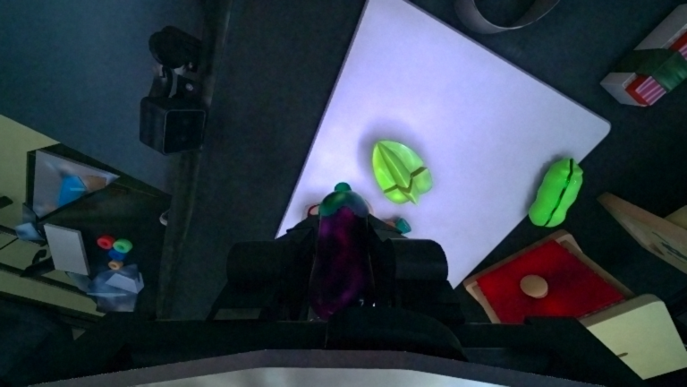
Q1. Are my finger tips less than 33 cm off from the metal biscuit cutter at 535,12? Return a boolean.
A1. true

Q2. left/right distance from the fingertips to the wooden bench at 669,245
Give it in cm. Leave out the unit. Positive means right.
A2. +33.4

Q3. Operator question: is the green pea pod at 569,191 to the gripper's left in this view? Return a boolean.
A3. false

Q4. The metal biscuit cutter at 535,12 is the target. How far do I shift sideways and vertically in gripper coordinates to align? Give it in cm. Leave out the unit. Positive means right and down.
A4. [+15.6, -15.0]

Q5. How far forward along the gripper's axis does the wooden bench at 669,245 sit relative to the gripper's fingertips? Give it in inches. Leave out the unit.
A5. 2.3

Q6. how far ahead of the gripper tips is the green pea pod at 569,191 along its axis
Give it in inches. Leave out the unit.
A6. 3.2

